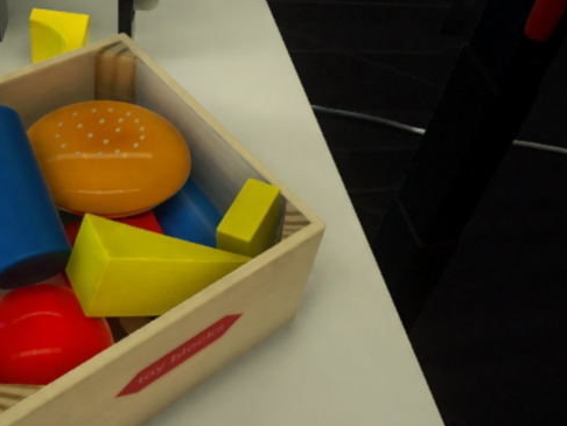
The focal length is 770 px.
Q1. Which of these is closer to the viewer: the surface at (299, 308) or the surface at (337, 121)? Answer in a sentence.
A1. Looking at the surface at (299, 308) and the surface at (337, 121), what sits nearer the lens is the surface at (299, 308).

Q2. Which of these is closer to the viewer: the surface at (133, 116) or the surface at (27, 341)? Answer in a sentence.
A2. Looking at the surface at (133, 116) and the surface at (27, 341), what sits nearer the lens is the surface at (27, 341).

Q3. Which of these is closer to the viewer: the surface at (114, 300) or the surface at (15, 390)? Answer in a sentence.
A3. Looking at the surface at (114, 300) and the surface at (15, 390), what sits nearer the lens is the surface at (15, 390).

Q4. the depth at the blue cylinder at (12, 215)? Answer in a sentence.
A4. From the viewpoint of this photo, the blue cylinder at (12, 215) is 25.6 centimetres away.

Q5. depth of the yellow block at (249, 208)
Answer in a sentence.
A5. The camera sees the yellow block at (249, 208) at a depth of 27.8 centimetres.

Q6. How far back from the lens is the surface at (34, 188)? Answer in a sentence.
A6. The camera sees the surface at (34, 188) at a depth of 26.5 centimetres.

